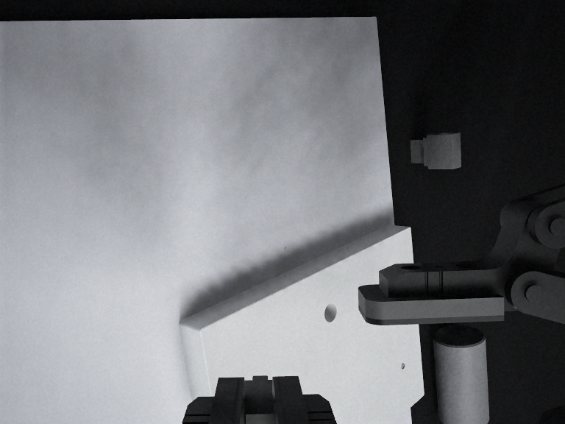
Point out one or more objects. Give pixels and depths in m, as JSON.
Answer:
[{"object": "thick grey cylinder", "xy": [465, 396], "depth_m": 0.366}, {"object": "grey block", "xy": [443, 155], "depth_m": 0.332}]

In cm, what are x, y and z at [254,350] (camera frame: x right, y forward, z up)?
(-1.2, 23.5, -5.7)

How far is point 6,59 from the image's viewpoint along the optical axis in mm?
173

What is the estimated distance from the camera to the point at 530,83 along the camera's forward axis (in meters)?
0.475

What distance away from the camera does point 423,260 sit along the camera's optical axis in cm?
36.8

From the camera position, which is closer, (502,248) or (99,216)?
(502,248)

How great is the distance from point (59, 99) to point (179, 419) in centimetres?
13.0

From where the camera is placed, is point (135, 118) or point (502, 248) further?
point (135, 118)

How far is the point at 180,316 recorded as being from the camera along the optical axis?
225 millimetres

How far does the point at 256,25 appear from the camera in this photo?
24.5 cm

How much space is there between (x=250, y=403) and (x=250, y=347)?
8.6 centimetres

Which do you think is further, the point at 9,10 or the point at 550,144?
the point at 550,144

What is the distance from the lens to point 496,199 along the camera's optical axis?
1.448 ft

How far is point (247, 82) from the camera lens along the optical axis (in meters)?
0.243

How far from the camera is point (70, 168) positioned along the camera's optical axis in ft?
0.622

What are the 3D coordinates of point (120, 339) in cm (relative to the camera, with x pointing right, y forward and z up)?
(-5.9, 20.7, -4.6)

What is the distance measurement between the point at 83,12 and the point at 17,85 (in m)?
0.038

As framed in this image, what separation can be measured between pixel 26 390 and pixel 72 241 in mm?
50
